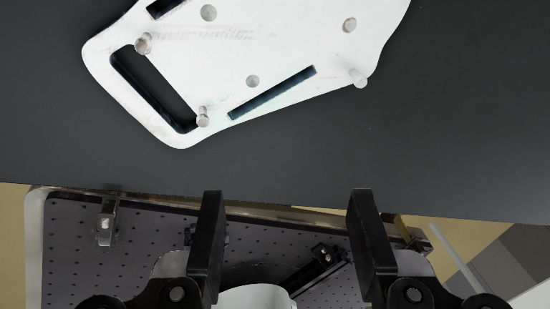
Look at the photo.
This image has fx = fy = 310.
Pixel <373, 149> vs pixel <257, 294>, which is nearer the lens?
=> Pixel <373, 149> is nearer the lens.
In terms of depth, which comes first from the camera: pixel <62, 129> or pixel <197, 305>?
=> Pretty sure it's pixel <197, 305>.
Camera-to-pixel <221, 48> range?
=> 261 millimeters, roughly.
